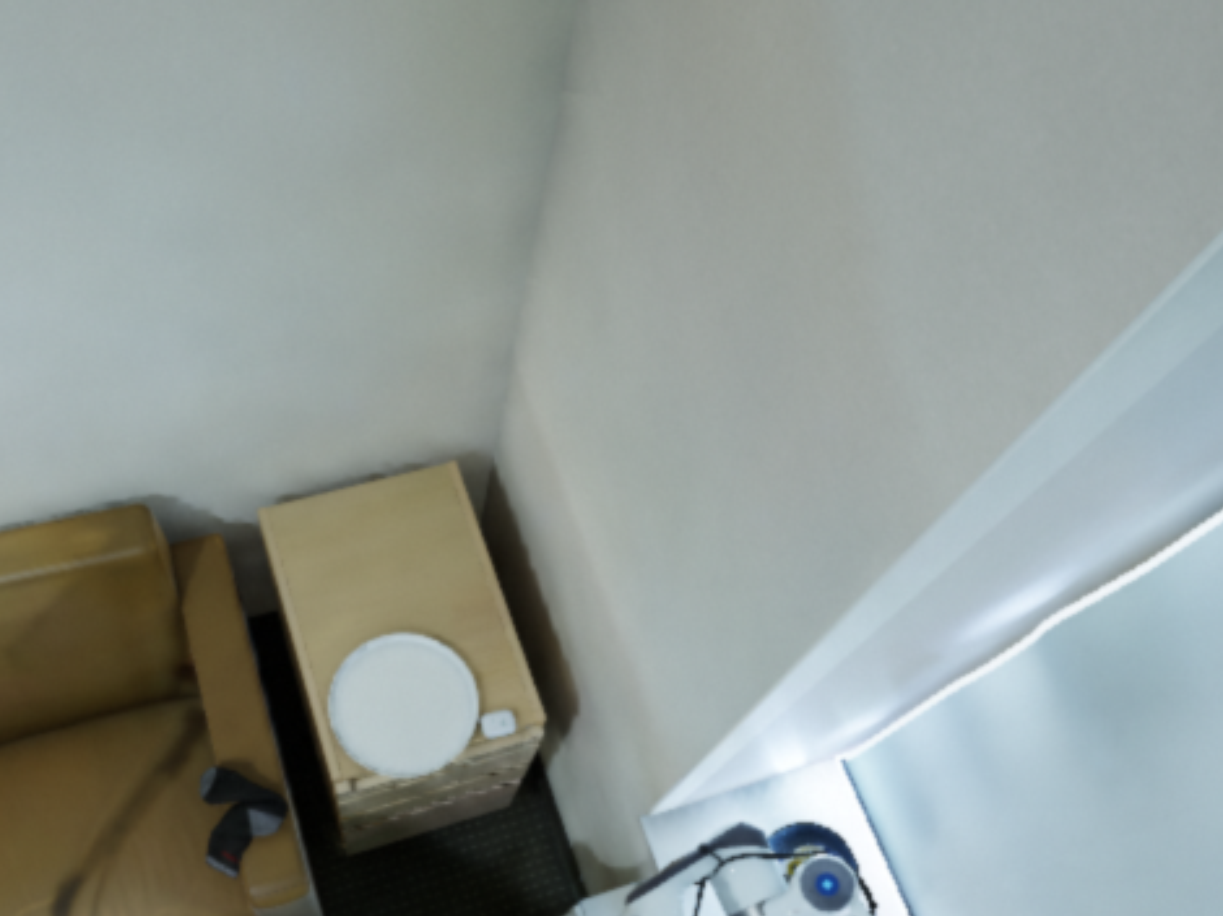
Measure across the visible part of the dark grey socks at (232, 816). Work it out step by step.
Actual span ~ 16.7 cm
Edge pixels: (208, 863), (252, 780)
Span in the image = sqrt((252 - 208)**2 + (863 - 780)**2) = 94 px
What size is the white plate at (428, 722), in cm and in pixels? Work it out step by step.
Actual span ~ 26.2 cm
Edge pixels: (352, 757), (456, 653)
Span in the image = sqrt((456 - 352)**2 + (757 - 653)**2) = 147 px
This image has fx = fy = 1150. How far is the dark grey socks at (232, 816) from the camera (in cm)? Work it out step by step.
Depth = focal length * actual span / span in the image = 1150 * 16.7 / 94 = 204.3 cm
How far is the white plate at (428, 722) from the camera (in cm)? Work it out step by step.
Depth = focal length * actual span / span in the image = 1150 * 26.2 / 147 = 205.0 cm
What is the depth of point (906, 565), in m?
1.025
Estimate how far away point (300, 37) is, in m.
1.299
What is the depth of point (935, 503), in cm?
94.1
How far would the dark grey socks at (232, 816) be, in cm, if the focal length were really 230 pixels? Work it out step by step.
Depth = focal length * actual span / span in the image = 230 * 16.7 / 94 = 40.9 cm
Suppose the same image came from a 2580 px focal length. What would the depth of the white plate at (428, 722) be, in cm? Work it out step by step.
Depth = focal length * actual span / span in the image = 2580 * 26.2 / 147 = 459.8 cm
